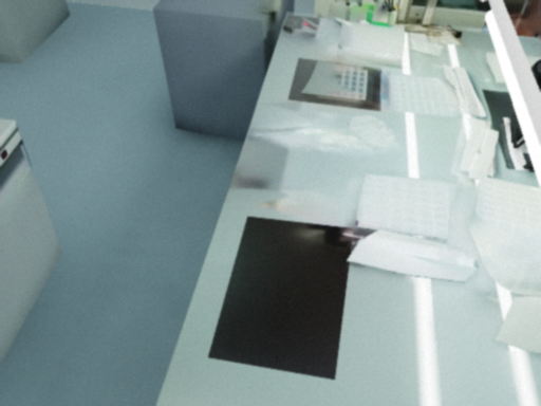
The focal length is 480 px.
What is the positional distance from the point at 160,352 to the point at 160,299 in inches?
9.76

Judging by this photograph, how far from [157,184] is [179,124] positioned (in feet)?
1.617

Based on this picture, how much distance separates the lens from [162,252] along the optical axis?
2268 millimetres

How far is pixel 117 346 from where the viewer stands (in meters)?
1.929

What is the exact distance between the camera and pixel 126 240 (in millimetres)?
2310

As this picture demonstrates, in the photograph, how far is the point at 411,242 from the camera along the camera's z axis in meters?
1.346

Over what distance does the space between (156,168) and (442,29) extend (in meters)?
1.622

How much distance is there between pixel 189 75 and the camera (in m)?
2.630

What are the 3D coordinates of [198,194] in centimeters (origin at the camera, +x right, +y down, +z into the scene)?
(-38.2, -4.7, 254.8)

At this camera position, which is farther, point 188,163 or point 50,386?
point 188,163

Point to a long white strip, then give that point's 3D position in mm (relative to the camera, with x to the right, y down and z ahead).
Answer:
(520, 162), at (836, -136, 1614)

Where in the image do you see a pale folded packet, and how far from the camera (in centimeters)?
(374, 247), 132.8 centimeters

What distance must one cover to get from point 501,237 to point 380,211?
1.094ft

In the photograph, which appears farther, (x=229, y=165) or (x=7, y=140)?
(x=229, y=165)

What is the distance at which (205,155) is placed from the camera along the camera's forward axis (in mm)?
2766

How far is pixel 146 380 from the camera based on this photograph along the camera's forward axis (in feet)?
6.023

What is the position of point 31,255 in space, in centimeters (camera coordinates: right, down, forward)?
(-97.8, 21.4, 197.1)

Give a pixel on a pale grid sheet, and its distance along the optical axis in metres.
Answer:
[434, 92], 1.899 metres

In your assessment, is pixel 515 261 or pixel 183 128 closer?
pixel 515 261

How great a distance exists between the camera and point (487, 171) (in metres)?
1.565
